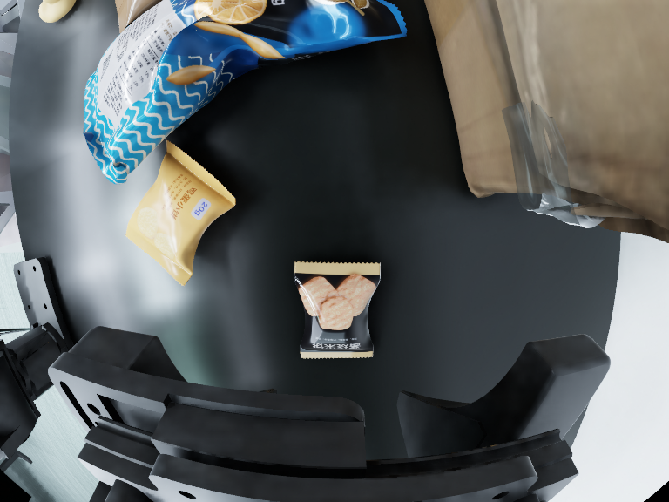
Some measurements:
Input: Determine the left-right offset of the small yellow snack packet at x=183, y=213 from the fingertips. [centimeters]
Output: 9.4 centimeters left
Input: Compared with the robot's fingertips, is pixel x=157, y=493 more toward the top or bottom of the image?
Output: bottom
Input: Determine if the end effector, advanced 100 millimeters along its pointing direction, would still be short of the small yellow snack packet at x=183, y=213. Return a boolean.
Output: false
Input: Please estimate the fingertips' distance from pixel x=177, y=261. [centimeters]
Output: 12.6 centimeters
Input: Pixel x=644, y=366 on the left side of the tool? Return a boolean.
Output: false
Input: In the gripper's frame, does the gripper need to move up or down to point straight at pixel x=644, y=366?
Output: down
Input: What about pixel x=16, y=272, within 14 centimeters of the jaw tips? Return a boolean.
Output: false
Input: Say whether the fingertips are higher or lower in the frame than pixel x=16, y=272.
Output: lower
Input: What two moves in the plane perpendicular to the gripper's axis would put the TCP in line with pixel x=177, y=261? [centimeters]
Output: 10.2 centimeters left and 5.8 centimeters up
